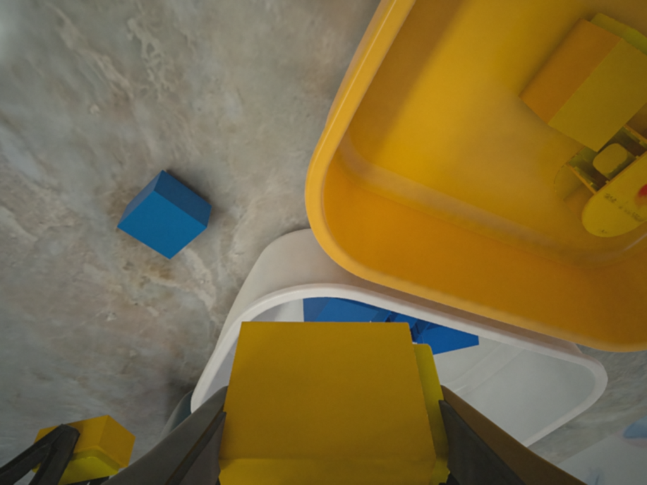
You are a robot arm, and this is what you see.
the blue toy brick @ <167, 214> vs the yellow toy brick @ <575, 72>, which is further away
The blue toy brick.

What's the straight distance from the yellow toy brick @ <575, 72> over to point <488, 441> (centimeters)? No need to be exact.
17 centimeters.

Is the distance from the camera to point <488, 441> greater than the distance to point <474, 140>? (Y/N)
N.

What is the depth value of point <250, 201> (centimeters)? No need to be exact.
24 centimeters.

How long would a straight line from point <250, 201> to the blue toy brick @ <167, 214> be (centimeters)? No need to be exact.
5 centimeters.

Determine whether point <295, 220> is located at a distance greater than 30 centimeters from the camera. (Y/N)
N.

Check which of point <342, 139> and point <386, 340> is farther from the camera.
Point <342, 139>.

